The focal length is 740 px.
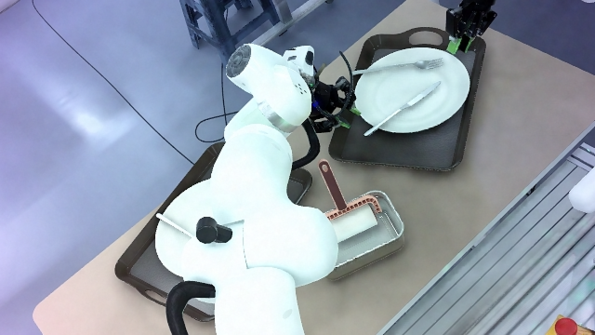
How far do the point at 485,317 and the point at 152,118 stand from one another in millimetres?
2115

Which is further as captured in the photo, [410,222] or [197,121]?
[197,121]

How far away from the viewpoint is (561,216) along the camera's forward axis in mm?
1541

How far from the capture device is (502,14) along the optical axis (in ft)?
9.967

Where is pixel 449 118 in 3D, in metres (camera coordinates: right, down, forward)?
(0.328, -0.105, 1.588)

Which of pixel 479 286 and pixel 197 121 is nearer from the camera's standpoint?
pixel 479 286

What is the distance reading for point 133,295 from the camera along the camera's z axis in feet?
5.022

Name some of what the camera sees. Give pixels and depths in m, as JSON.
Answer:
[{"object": "silver fork", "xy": [423, 65], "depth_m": 1.690}, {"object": "lint roller", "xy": [356, 226], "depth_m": 1.440}]

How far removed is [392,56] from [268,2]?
1.605 metres

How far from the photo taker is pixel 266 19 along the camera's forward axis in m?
3.255

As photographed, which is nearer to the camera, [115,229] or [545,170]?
[545,170]

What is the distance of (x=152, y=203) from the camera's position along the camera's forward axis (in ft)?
9.578

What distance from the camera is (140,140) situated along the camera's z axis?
3164mm

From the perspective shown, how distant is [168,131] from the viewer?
3.152 metres

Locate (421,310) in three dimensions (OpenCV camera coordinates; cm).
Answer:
(25.2, 29.0, 149.5)

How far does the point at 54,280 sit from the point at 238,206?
2022 millimetres

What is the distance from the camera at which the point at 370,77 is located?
1.710 meters

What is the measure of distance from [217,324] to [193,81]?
247.5 cm
